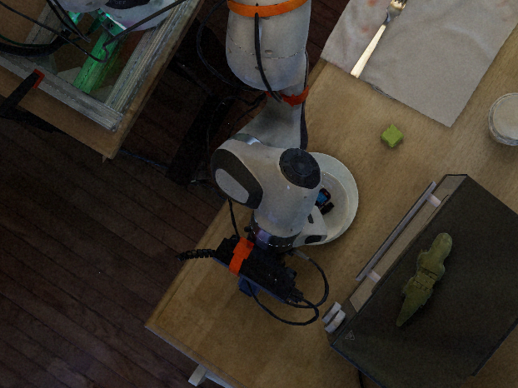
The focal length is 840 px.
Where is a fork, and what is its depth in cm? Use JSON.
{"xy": [362, 61], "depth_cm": 157.3}
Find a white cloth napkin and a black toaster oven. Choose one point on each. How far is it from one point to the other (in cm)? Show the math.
White cloth napkin: pixel (448, 49), depth ~ 156.5 cm
Black toaster oven: pixel (480, 266), depth ~ 135.1 cm
Offset in the image plane ~ 39.4 cm
Depth offset = 156.5 - 135.1 = 21.4 cm
Distance = sqrt(offset in the image plane**2 + depth offset**2) = sqrt(39.4**2 + 21.4**2) = 44.8 cm
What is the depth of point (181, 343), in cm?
159.4
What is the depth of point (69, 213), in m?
2.552
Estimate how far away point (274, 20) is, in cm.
107.7
